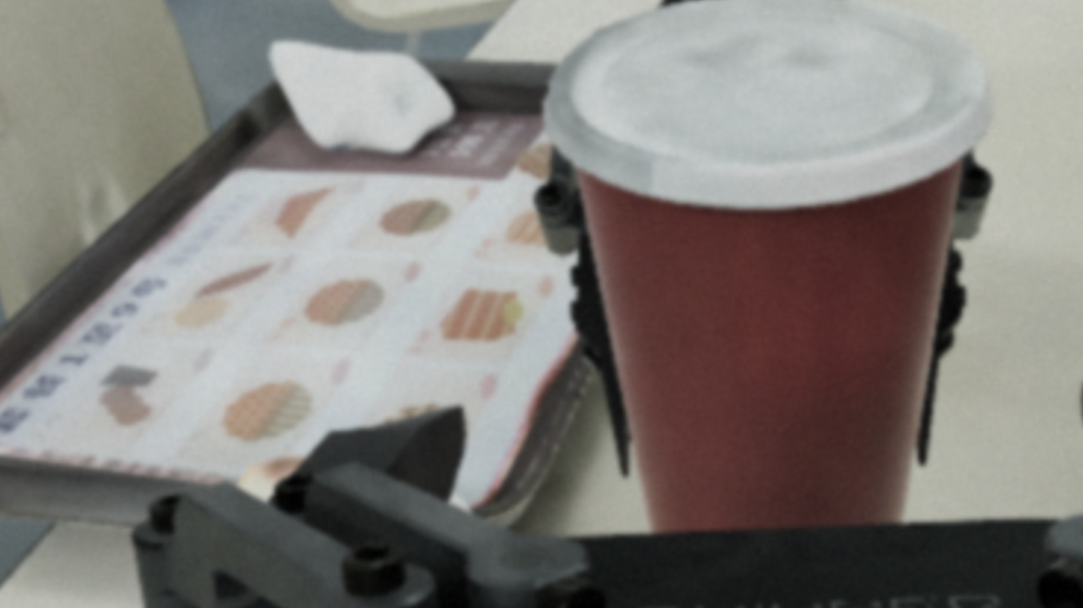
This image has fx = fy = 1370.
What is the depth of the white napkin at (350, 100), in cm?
84.4
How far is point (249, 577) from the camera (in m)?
0.132
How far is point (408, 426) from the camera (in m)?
0.191
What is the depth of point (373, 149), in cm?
83.1
